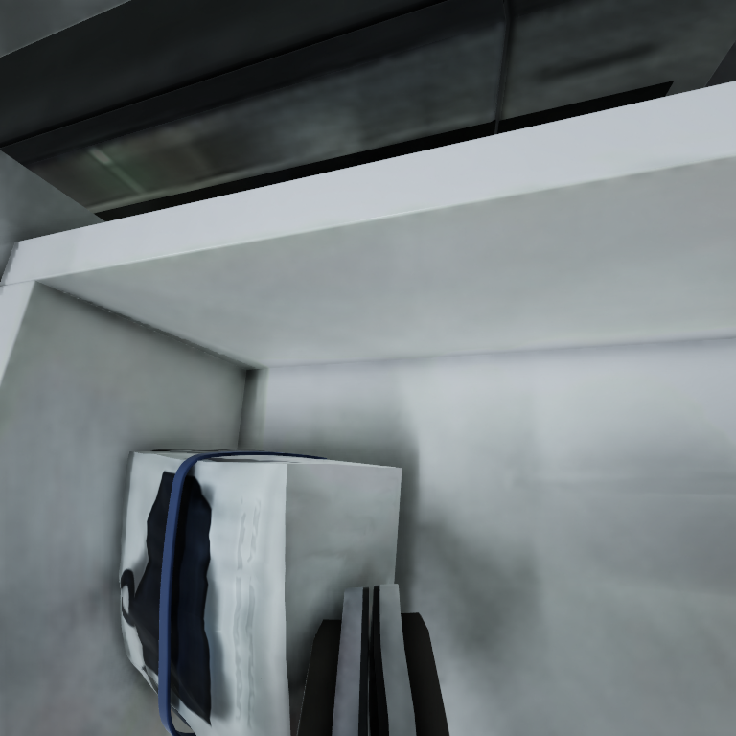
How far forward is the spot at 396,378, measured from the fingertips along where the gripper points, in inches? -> Approximately 3.6 inches.
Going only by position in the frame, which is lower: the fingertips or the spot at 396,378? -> In the frame, the fingertips appear lower than the spot at 396,378.
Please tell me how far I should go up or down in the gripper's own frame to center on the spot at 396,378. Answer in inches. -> The gripper should go 1.7 inches up.
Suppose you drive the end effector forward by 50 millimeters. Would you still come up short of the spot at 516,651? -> No.
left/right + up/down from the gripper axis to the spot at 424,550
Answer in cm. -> In the gripper's frame, pointing the fingers straight at the spot at 424,550 calls for a shift of 2.5 centimeters right and 2.7 centimeters down.
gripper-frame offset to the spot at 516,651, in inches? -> Move the gripper 2.3 inches right, 2.1 inches down and 1.0 inches forward.
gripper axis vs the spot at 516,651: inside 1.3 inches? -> No.
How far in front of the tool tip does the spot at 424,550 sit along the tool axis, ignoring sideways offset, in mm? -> About 50 millimeters.
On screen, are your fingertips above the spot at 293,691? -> Yes.
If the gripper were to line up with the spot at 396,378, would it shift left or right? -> Right.
